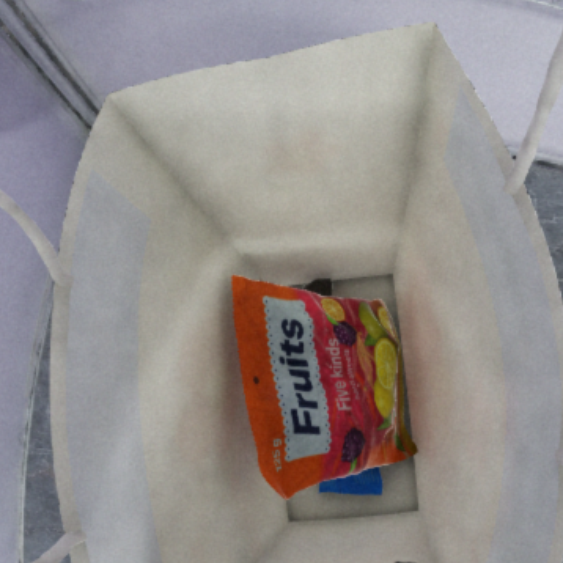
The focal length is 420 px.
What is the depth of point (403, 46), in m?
0.12
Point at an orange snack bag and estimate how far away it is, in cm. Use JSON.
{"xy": [327, 404], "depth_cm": 25.2}
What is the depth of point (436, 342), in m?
0.24
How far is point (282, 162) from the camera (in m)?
0.18
